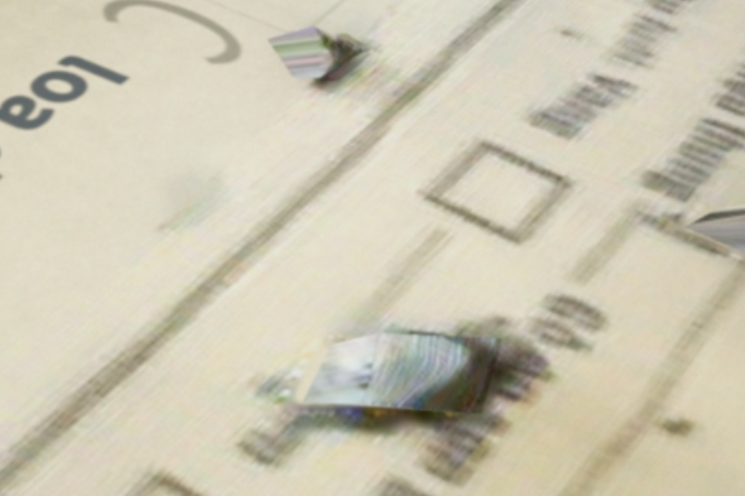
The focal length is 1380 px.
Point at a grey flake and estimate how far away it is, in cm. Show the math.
Position in the image: (408, 376)
Edges: (321, 364), (485, 375)
Apparent span = √((485 − 321)² + (375 − 364)²) = 164 px
Actual span ≈ 3.2 cm
Depth = focal length × actual span / apparent span = 1380 × 3.2 / 164 = 26.9 cm
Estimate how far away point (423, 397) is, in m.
0.26
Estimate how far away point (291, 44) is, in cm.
33.3
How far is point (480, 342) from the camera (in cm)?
26.9
